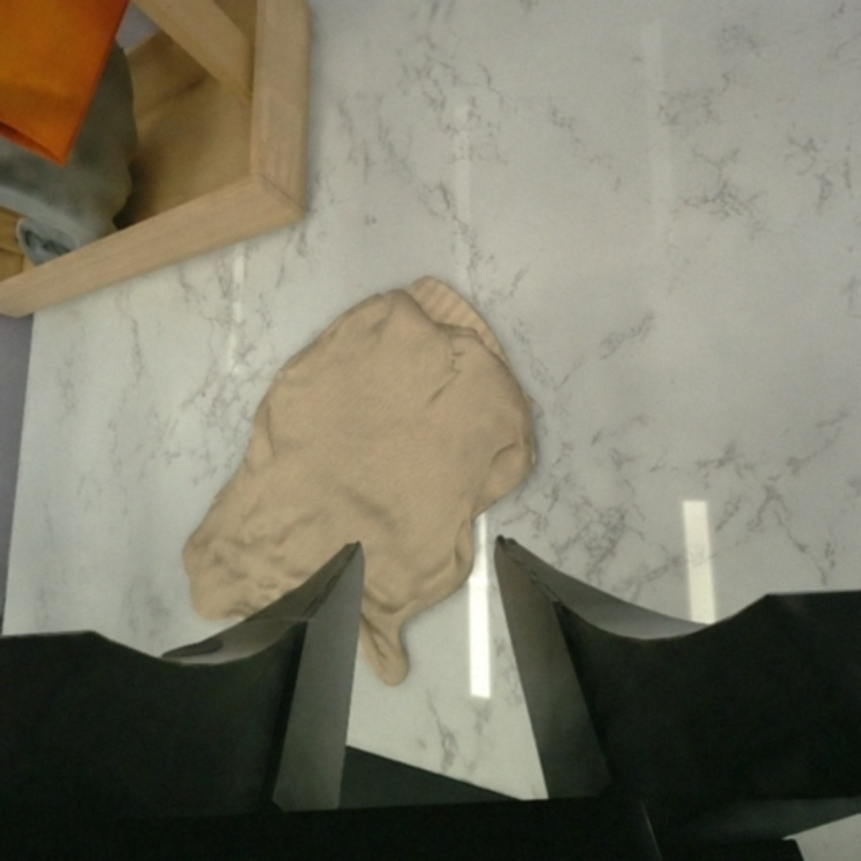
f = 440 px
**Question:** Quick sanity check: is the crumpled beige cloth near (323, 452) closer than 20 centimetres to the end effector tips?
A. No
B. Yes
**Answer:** A

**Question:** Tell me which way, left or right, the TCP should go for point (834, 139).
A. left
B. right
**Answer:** B

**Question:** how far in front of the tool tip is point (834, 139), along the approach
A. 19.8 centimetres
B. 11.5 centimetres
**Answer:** A

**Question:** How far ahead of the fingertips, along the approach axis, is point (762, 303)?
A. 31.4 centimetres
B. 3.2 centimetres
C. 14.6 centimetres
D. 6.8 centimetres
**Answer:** C

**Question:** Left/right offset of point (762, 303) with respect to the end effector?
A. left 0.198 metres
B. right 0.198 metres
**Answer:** B

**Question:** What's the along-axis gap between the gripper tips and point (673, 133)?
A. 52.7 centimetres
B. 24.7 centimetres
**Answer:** B

